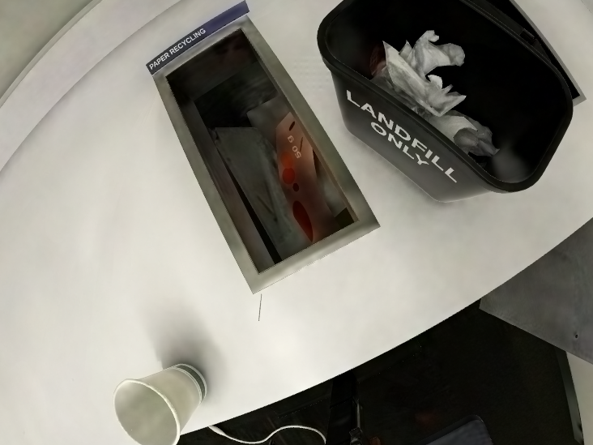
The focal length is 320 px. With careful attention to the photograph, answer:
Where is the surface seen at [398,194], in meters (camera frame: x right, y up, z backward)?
(0.115, 0.032, -0.352)

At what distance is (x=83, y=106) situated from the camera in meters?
0.442

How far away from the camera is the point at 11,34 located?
294mm

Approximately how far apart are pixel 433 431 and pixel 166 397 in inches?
50.05

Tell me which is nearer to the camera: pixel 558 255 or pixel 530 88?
pixel 530 88

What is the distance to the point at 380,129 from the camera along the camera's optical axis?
271mm

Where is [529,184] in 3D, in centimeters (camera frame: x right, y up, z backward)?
(15.4, 2.9, -17.7)

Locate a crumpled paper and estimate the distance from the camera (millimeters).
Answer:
(417, 61), 248 millimeters

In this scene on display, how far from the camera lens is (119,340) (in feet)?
1.303

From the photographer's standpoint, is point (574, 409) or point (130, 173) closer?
point (130, 173)

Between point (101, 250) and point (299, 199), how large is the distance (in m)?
0.328

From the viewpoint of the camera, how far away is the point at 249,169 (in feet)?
2.086

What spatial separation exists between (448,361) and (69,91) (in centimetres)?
142.2

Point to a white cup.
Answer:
(166, 393)

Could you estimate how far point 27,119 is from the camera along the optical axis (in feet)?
1.428

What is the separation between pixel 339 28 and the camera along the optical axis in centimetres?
22.6

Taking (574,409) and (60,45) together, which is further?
(574,409)

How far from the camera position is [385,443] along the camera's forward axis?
3.608 feet

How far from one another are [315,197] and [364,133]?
0.239 meters
